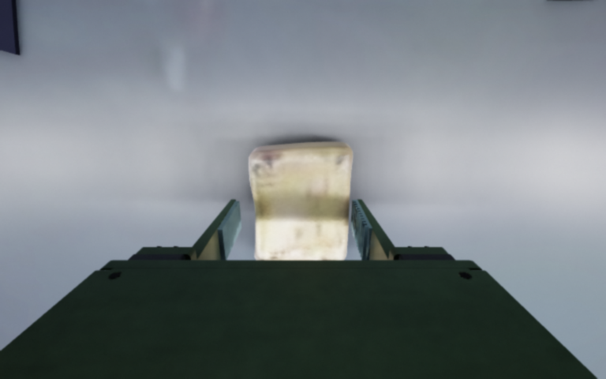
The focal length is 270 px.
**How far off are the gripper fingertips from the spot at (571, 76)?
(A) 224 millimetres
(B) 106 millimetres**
(A)

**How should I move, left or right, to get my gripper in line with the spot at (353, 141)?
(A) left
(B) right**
(B)

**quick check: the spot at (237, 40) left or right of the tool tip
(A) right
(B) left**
(B)

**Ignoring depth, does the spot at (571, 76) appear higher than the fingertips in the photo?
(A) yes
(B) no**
(A)

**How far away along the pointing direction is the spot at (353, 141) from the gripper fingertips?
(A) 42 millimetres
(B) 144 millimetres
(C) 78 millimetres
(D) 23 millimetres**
(D)

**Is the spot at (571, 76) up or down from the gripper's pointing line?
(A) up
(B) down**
(A)

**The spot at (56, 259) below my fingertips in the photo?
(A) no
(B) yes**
(B)

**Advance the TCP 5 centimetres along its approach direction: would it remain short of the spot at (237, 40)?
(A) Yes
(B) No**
(B)

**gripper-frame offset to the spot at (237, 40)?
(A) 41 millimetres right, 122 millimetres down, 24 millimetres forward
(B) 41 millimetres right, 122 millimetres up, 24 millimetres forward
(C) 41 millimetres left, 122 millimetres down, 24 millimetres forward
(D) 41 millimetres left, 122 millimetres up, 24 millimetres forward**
(D)

